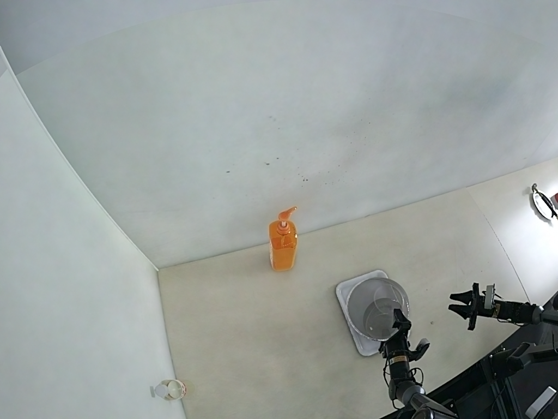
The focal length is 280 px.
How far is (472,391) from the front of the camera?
26.42 inches

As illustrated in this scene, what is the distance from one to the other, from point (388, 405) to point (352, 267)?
491mm

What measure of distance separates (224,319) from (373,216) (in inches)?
26.27

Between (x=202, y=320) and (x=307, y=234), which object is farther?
(x=307, y=234)

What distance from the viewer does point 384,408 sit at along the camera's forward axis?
672 millimetres

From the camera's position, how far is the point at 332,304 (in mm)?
869

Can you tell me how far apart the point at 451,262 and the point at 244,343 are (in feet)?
2.688

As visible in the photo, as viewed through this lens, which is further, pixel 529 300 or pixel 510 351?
pixel 529 300

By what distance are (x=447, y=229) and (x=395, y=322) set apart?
0.570m

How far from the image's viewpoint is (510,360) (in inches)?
22.66

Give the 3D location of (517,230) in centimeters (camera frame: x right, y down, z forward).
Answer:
(117.5, 10.3, 102.7)

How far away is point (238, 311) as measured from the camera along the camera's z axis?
2.800ft

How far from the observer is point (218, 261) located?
94.7 cm

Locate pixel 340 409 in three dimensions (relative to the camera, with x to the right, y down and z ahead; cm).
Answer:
(18.4, 60.0, 67.9)

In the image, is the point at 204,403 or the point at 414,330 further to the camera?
the point at 414,330

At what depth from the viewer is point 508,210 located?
3.576ft

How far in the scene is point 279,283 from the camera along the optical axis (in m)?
0.907
